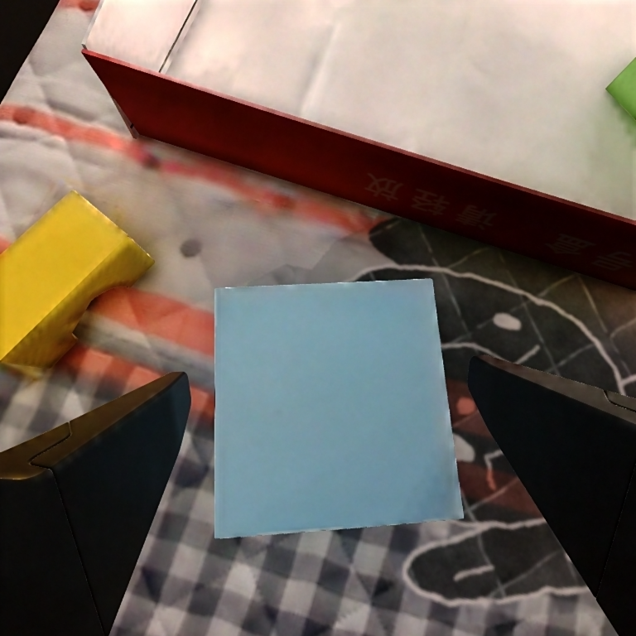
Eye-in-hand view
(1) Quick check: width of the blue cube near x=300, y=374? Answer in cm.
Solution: Roughly 5.8 cm.
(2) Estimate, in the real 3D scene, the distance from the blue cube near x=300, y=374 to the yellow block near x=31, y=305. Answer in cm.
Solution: Roughly 10.1 cm.
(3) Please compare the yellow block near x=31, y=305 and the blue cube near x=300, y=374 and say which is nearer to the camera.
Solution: The blue cube.
